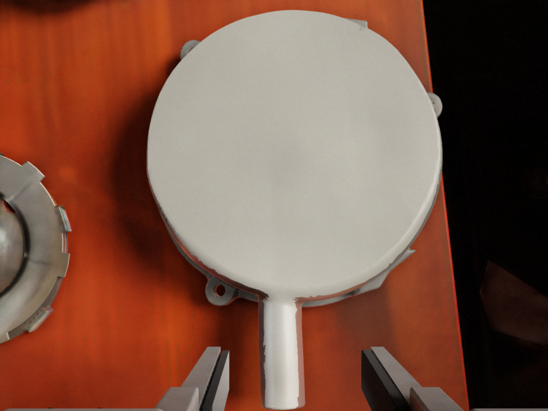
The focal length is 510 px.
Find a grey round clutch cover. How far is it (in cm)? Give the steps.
Pixel: (298, 138)
Opposite edges: (228, 24), (371, 290)
Apparent span = √((371 - 228)² + (290 - 24)²) = 302 px
Real span ≈ 11.9 cm
Depth = focal length · real span / apparent span = 510 · 11.9 / 302 = 20.1 cm
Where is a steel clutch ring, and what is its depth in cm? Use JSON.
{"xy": [37, 257], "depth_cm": 22.3}
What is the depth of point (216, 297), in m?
0.22
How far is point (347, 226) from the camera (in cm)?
19.6
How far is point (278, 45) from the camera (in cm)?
20.3
